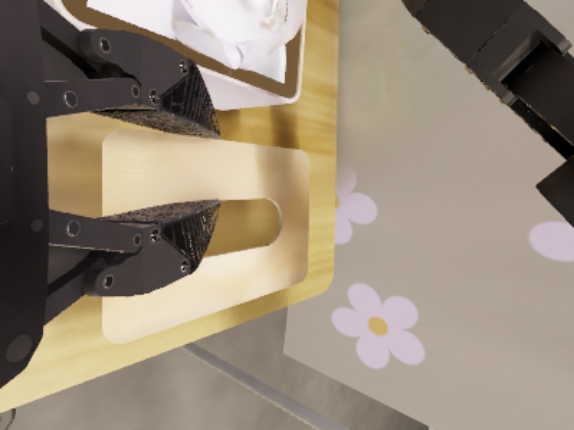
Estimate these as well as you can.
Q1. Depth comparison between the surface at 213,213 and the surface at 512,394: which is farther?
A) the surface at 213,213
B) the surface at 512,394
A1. B

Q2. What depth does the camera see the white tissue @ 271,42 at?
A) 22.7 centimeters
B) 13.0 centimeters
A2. A

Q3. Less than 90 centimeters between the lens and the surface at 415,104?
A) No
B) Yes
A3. B

